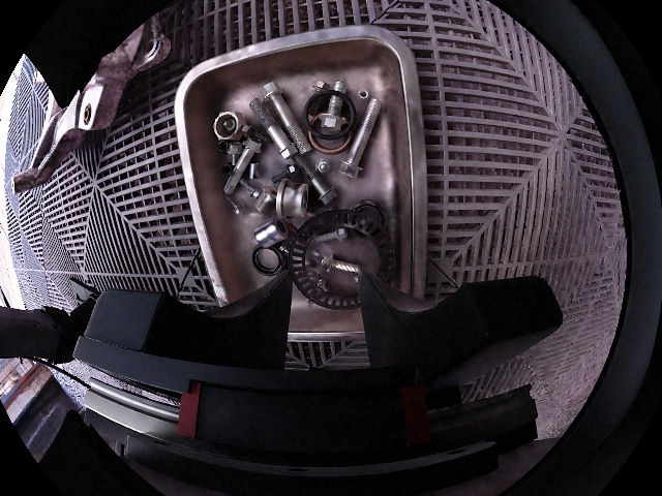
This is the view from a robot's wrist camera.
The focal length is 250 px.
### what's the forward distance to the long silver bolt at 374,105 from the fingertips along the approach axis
10.2 cm

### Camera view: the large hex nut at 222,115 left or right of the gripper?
left

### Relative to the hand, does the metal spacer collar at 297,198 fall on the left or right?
left

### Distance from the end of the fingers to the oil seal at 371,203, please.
8.1 cm

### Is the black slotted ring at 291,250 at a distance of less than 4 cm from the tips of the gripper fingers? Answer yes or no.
no

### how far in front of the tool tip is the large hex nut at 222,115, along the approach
11.3 cm

